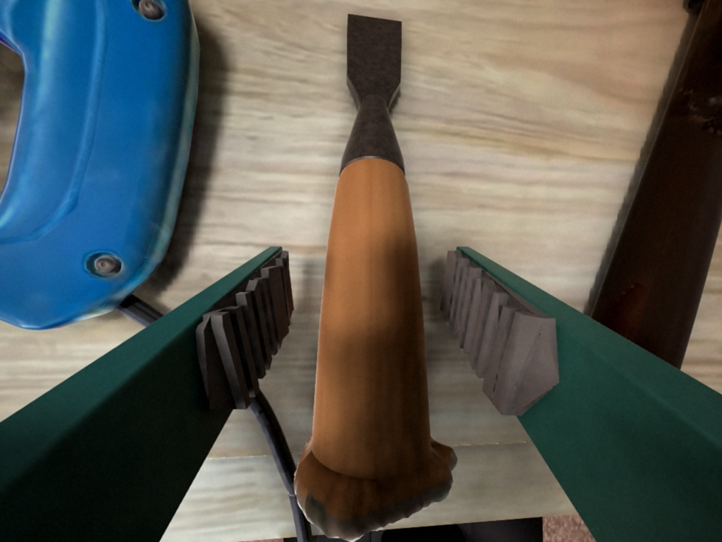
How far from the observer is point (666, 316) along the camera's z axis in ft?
0.32

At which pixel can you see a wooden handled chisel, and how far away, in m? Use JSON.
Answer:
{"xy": [371, 464], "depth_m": 0.062}

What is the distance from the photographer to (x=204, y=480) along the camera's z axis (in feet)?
0.35

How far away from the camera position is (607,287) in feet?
0.37

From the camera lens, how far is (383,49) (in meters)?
0.11

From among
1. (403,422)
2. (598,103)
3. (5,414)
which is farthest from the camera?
(598,103)

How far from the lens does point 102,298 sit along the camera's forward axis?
82 millimetres

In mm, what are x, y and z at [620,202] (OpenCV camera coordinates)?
(139, -37, 127)

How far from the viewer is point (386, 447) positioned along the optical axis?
0.207 feet

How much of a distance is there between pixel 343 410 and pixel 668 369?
0.207 feet

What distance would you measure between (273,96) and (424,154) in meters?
0.08

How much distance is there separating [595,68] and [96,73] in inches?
8.88

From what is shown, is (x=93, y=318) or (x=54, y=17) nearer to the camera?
(x=54, y=17)

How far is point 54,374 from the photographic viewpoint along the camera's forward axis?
0.10 metres

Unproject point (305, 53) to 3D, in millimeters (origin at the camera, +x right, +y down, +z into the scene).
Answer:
(-27, -106, 116)

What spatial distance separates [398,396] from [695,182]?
6.25 inches

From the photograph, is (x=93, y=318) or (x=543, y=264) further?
(x=543, y=264)

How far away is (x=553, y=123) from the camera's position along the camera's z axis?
0.13 m
